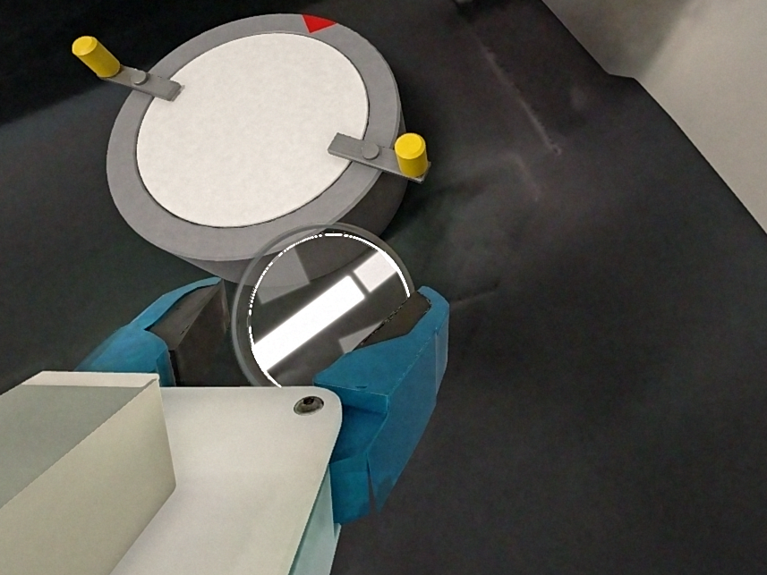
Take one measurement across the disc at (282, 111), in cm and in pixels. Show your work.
Real size ≈ 16.8 cm
Opposite edges: (150, 192), (355, 68)
Apparent size = sqrt((355 - 150)^2 + (192 - 68)^2) = 240 px
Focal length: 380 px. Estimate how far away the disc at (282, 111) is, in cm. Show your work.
Depth = focal length * real size / apparent size = 380 * 16.8 / 240 = 26.6 cm
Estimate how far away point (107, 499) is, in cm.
5.7
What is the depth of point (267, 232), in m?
0.242
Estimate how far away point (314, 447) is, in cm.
8.4
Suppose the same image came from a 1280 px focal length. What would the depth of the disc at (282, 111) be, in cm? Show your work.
Depth = focal length * real size / apparent size = 1280 * 16.8 / 240 = 89.6 cm
